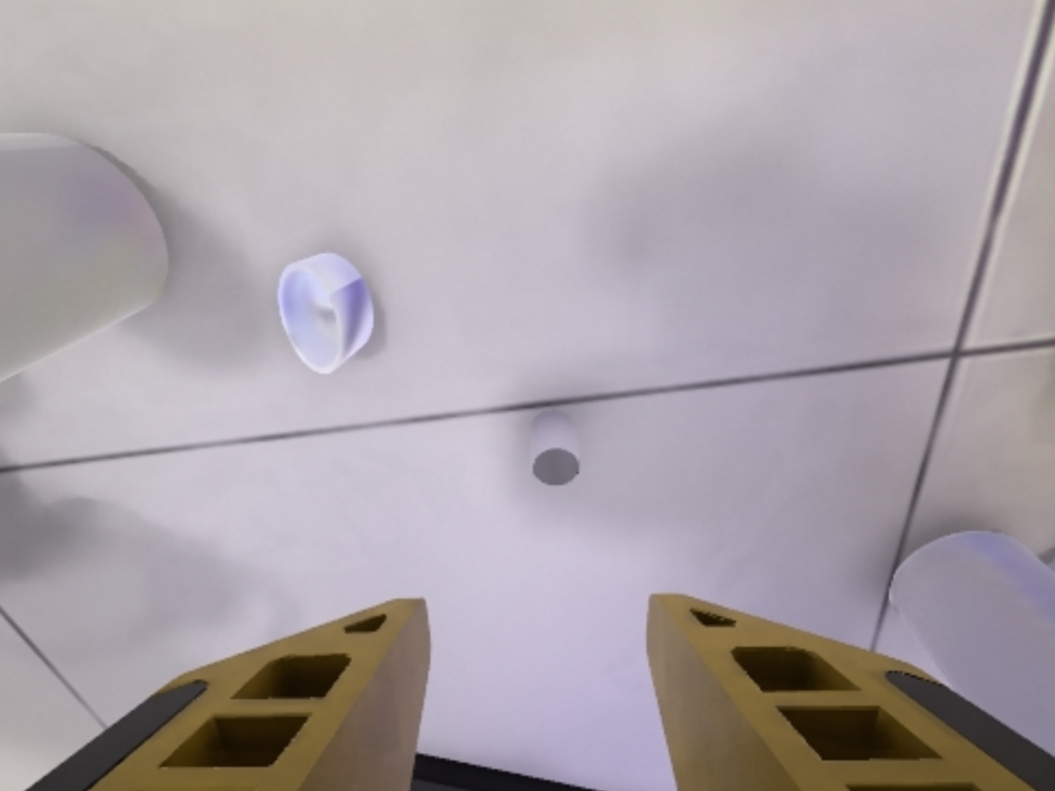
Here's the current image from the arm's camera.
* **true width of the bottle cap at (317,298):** 0.027 m
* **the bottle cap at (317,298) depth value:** 0.159 m
